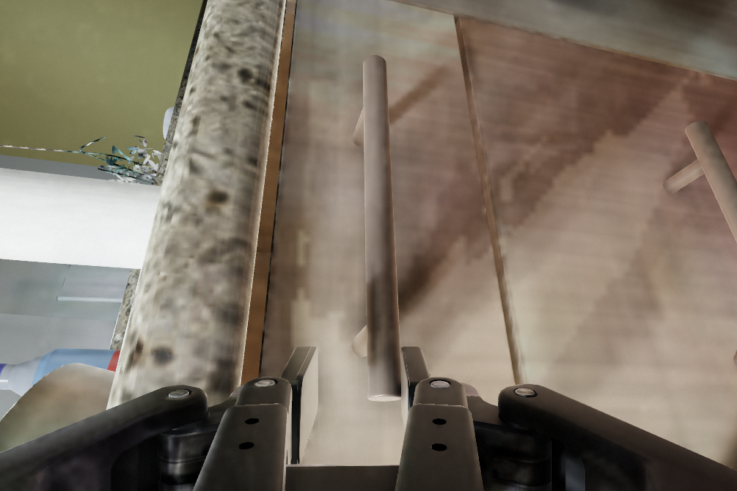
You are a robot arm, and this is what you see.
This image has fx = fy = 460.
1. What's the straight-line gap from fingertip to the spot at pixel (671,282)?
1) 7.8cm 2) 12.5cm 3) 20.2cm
3
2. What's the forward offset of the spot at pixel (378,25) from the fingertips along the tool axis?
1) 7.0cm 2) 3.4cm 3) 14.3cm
3
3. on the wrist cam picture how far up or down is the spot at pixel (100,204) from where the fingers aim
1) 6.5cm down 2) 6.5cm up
2
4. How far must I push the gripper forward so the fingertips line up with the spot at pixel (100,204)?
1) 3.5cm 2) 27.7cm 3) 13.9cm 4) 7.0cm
2
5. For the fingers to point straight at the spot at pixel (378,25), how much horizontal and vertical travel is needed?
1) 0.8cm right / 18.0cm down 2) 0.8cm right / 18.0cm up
2
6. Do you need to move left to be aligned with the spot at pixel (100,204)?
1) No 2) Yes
2
